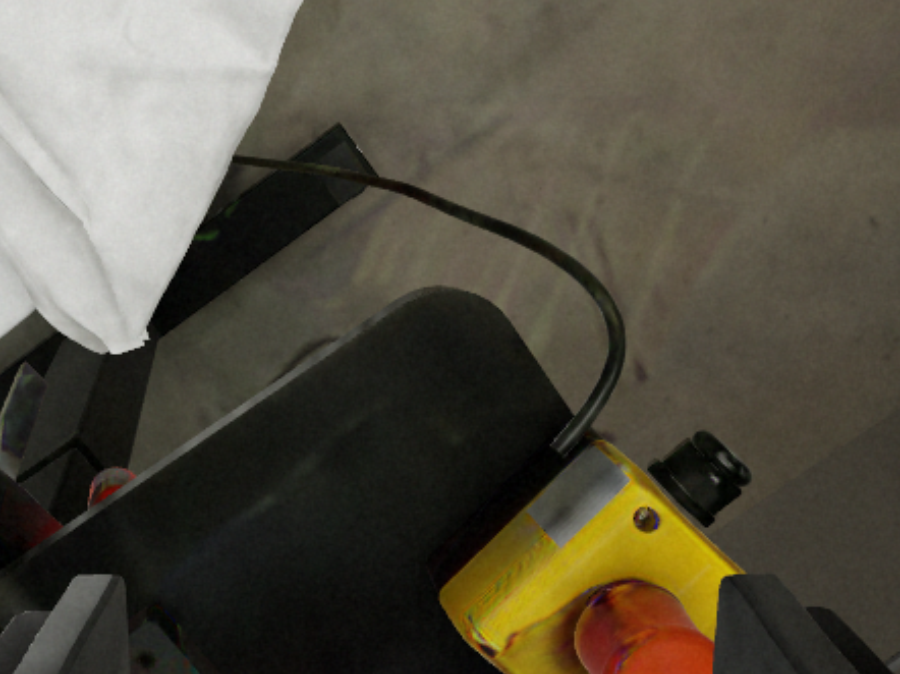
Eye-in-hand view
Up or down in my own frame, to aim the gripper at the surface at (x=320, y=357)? down
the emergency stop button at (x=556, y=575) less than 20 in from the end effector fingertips yes
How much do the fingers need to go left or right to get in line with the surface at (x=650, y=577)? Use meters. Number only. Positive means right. 0.084
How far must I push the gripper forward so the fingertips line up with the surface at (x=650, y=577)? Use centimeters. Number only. 18.6
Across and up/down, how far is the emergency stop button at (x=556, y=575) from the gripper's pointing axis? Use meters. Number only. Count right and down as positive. 0.054, 0.075
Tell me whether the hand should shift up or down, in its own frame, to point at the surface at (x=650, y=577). down
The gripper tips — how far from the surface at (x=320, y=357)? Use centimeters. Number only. 23.8
